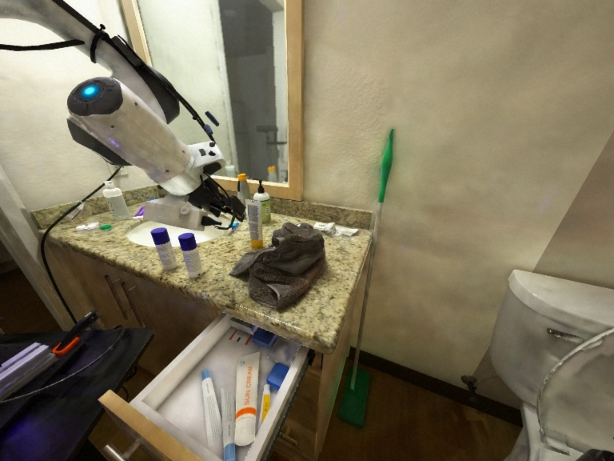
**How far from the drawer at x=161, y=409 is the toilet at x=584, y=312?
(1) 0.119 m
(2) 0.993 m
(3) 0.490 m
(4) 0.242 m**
2

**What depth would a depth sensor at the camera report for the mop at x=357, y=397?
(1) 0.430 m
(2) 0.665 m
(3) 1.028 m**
3

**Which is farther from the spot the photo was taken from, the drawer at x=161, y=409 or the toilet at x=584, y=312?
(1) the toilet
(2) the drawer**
1

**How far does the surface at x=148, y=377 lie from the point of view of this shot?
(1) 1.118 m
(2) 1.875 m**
1

